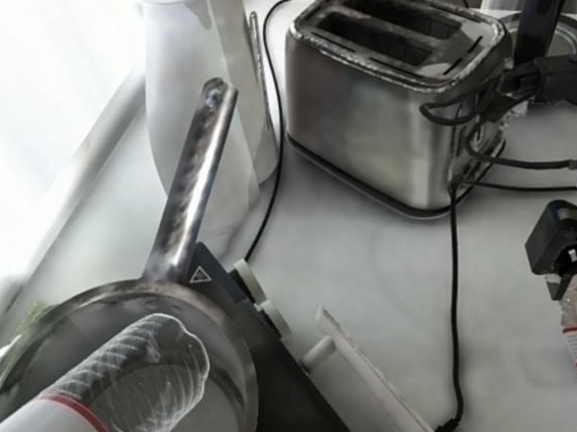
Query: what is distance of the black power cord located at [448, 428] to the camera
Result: Its depth is about 0.519 m.
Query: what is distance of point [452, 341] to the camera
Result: Its depth is about 0.584 m.
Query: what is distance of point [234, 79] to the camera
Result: Its depth is about 0.593 m.
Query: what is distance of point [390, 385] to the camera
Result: Its depth is about 0.346 m.
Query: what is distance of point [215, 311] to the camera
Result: Its depth is about 0.315 m.
